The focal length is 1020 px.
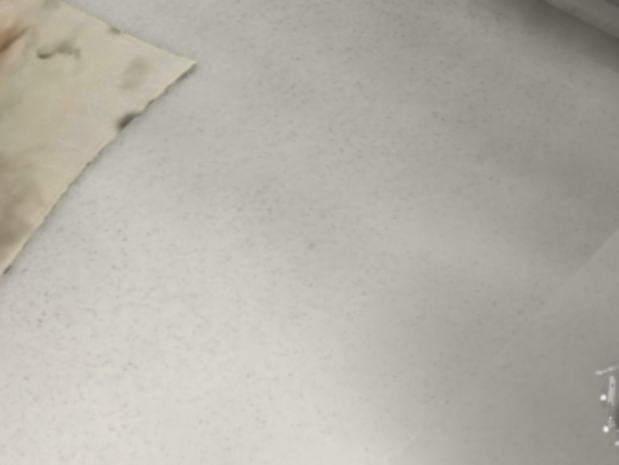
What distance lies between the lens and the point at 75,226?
77.6cm

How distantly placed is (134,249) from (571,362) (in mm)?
324

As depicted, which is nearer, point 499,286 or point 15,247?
point 499,286

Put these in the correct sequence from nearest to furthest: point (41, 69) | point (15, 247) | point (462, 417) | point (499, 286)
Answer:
point (462, 417) < point (499, 286) < point (15, 247) < point (41, 69)

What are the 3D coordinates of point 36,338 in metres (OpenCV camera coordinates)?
(-0.191, 0.074, 0.725)

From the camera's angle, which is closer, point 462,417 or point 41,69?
point 462,417

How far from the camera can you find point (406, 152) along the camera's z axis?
0.739 m

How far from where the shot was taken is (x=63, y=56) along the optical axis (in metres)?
0.889

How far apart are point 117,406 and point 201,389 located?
0.057m

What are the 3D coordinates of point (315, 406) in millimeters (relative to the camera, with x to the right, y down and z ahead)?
(4, 109, 640)

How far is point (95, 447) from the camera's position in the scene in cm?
66.3

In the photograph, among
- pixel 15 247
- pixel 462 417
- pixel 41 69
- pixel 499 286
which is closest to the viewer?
pixel 462 417

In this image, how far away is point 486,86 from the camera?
757mm

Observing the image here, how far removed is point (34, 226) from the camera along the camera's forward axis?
78.2 cm

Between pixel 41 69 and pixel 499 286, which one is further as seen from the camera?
pixel 41 69

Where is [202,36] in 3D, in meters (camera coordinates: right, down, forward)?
(-0.090, -0.166, 0.865)

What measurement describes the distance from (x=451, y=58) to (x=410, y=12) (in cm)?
6.6

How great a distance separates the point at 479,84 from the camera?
75.9cm

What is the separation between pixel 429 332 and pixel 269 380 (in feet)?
0.351

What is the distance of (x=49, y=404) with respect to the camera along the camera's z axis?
69.0 cm

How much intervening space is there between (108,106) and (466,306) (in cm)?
35.6

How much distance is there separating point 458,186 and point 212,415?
9.06 inches

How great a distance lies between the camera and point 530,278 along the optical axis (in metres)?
0.654
